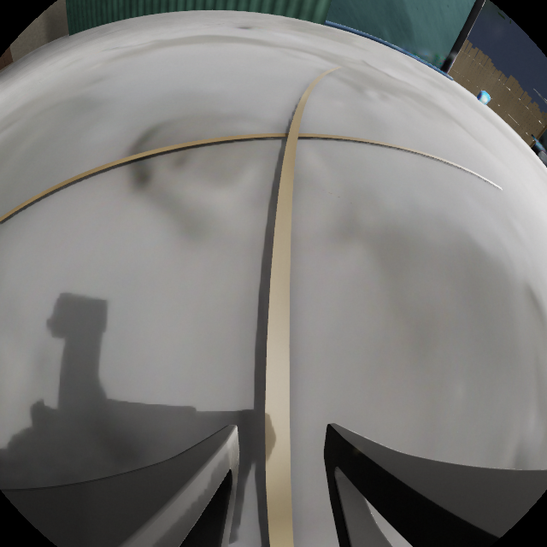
(1) Along the approach direction, how far must the gripper still advance to reach pixel (285, 344)?
A. 4.4 cm
B. 3.0 cm
C. 6.6 cm
D. 2.0 cm
Solution: A
(2) How far would my fingertips travel in a straight line to get to pixel (280, 337)?
A. 2.3 cm
B. 3.4 cm
C. 5.1 cm
Solution: C
(3) in gripper frame, up/down to pixel (285, 344)?
A. 2.1 cm down
B. 2.1 cm up
Solution: B
